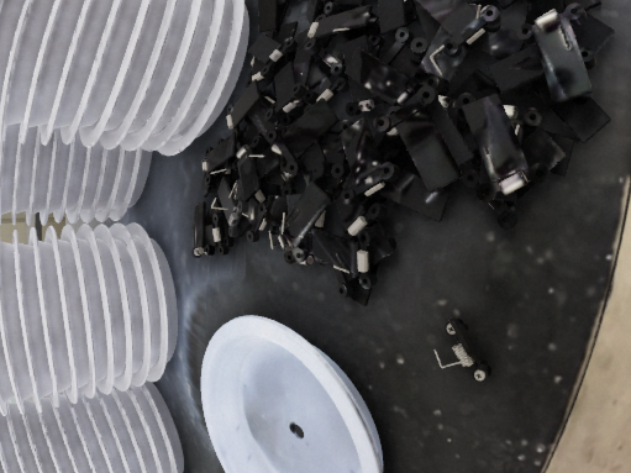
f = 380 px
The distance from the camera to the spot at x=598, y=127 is 12.0 centimeters.
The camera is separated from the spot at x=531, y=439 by 13.9 centimeters.
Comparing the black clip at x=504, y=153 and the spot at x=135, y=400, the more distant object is the spot at x=135, y=400.
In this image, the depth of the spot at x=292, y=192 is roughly 23.7 centimeters.
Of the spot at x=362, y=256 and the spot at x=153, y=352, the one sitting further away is the spot at x=153, y=352.
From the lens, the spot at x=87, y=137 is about 27.4 centimeters away.
